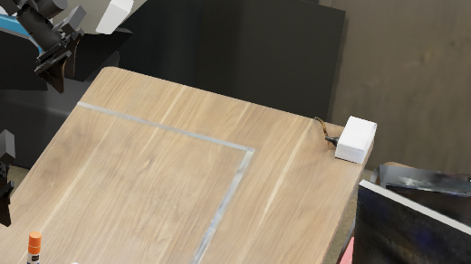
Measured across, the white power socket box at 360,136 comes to 0.08 metres.
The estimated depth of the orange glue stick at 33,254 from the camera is 4.47 metres.
